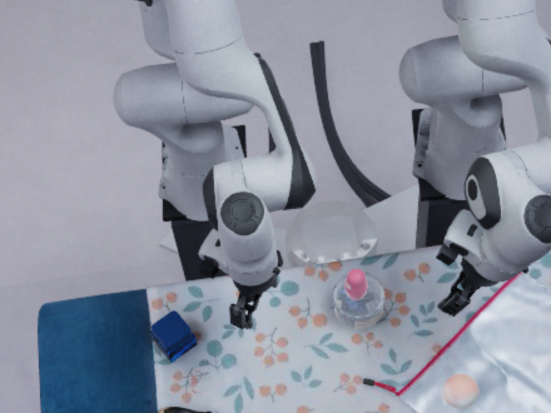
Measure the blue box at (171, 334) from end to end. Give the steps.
True span ≈ 8.1 cm
Endpoints: (161, 319), (185, 353)
Apparent span = sqrt((185 - 161)^2 + (353 - 319)^2) = 42 px
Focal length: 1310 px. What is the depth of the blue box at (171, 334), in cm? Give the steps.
Depth = focal length * true span / apparent span = 1310 * 8.1 / 42 = 252.6 cm
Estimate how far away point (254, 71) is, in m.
2.036
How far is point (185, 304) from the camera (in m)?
2.537
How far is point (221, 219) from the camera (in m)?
2.071
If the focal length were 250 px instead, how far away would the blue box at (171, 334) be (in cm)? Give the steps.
Depth = focal length * true span / apparent span = 250 * 8.1 / 42 = 48.2 cm
